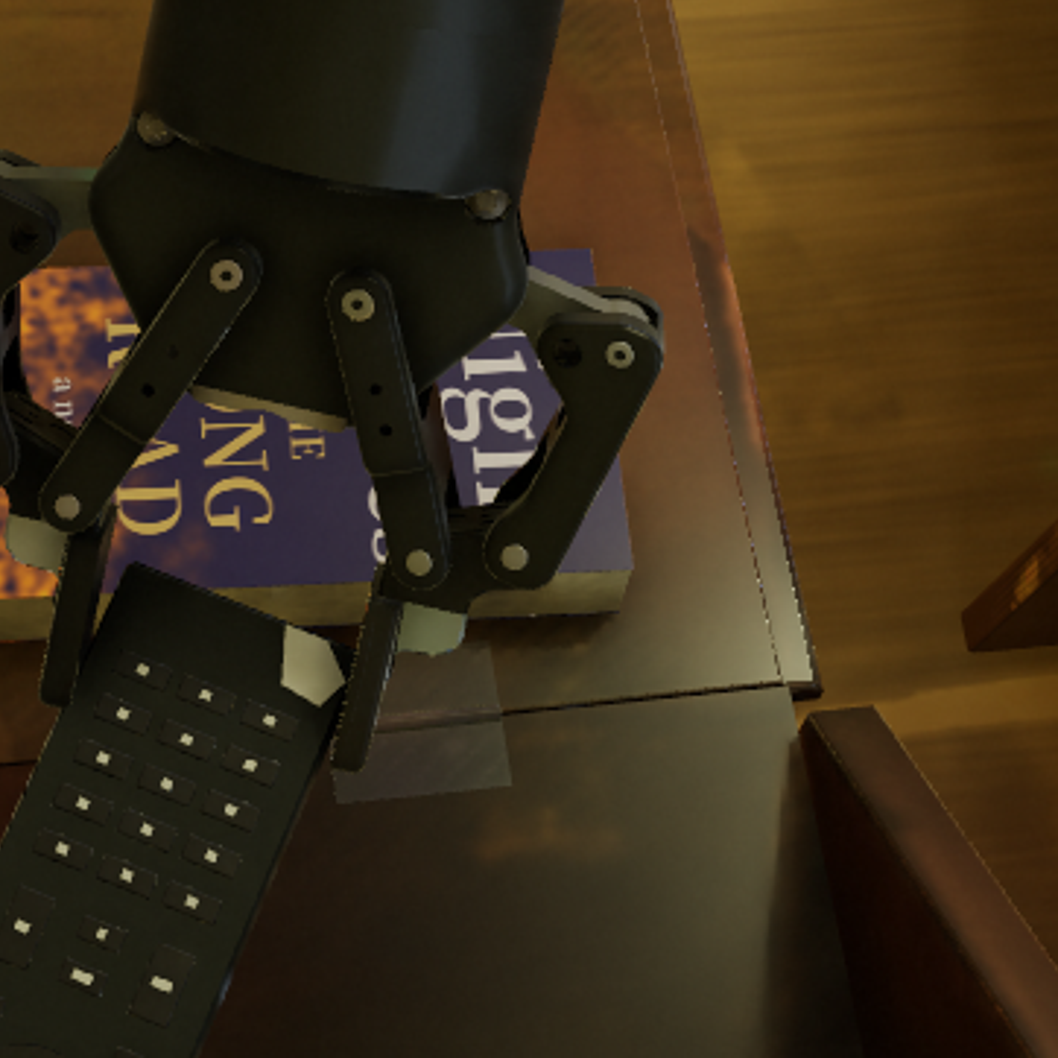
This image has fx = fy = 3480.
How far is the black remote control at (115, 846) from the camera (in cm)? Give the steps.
Real size ≈ 5.1 cm
Opposite edges: (17, 804), (260, 908)
Size in the image = sqrt((260 - 17)^2 + (908 - 804)^2) = 264 px
Depth = focal length * real size / size in the image = 3480 * 5.1 / 264 = 67.2 cm
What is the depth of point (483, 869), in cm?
97.0
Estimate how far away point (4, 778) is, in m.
0.97
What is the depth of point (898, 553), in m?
1.92
